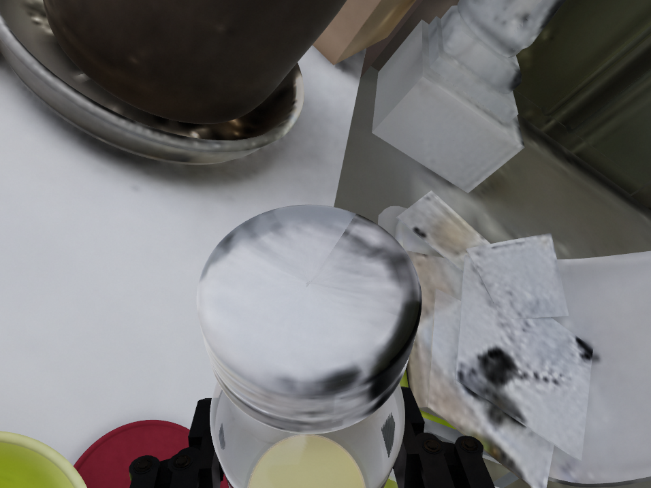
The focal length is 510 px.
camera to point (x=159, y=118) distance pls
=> ~41.7 centimeters
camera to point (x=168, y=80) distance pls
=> ~36.5 centimeters
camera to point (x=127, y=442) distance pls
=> ~27.8 centimeters
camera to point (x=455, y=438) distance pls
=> ~78.9 centimeters
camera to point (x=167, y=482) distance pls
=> ~13.5 centimeters
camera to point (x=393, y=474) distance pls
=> ~69.7 centimeters
